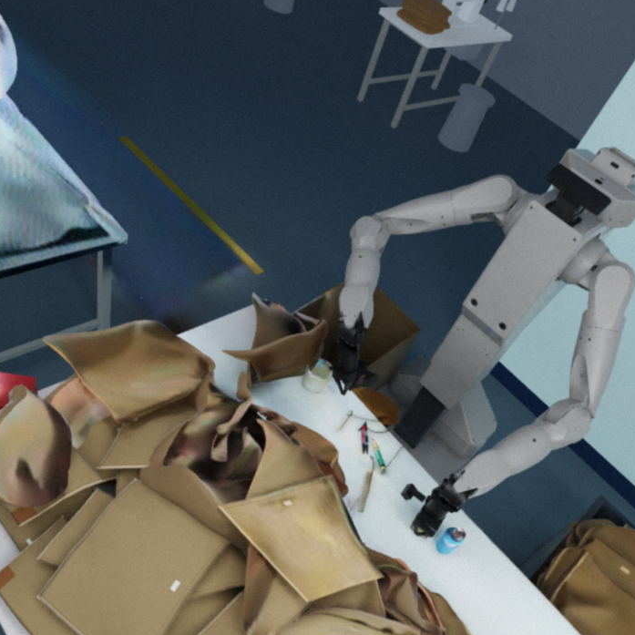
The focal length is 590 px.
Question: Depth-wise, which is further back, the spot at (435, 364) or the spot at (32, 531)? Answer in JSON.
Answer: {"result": "spot at (435, 364)"}

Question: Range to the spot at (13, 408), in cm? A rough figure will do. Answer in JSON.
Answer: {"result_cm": 136}

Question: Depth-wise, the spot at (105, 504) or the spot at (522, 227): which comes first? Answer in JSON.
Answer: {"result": "spot at (105, 504)"}

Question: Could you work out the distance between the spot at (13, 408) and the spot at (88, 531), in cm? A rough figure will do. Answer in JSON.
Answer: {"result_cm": 34}

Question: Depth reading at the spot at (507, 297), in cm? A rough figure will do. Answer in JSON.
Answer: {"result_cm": 183}

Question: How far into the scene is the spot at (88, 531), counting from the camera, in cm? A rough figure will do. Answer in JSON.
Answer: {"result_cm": 130}

